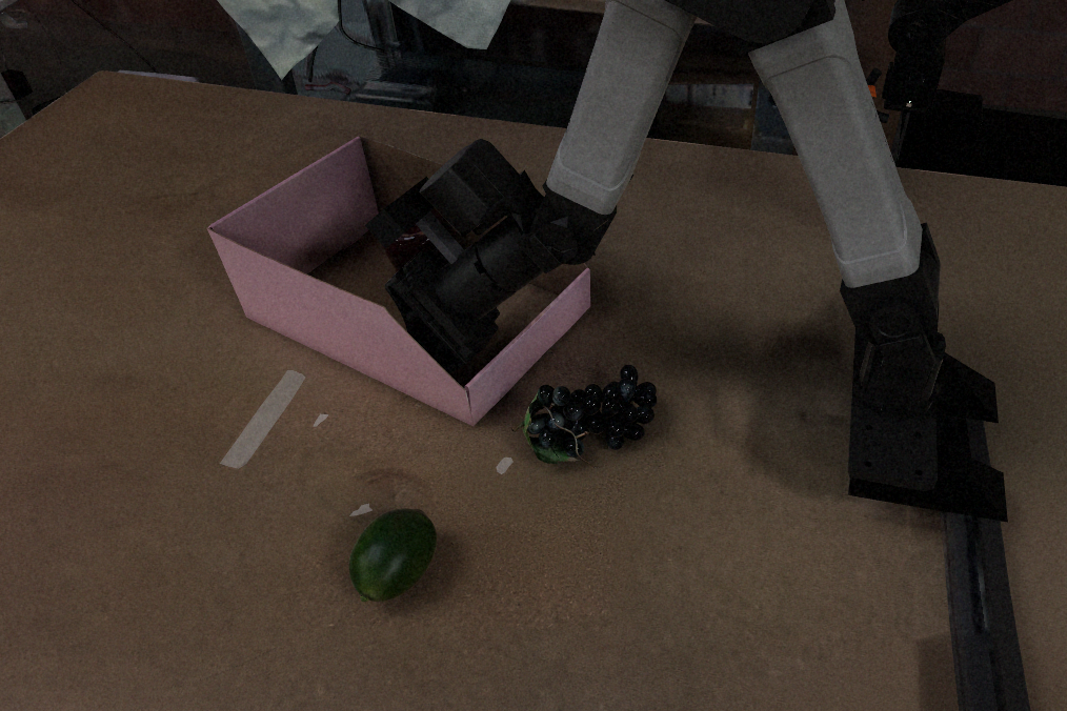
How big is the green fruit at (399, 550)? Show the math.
True size: about 7.2 cm
Opposite edges: (349, 575), (436, 532)
Apparent size = sqrt((436 - 349)^2 + (575 - 532)^2) = 97 px
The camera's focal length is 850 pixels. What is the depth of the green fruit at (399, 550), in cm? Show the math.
Distance = focal length * true size / apparent size = 850 * 7.2 / 97 = 63.1 cm
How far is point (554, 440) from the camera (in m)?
0.760
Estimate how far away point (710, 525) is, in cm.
73.5
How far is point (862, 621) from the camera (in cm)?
67.4
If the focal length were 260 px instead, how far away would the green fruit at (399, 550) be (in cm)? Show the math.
Distance = focal length * true size / apparent size = 260 * 7.2 / 97 = 19.3 cm
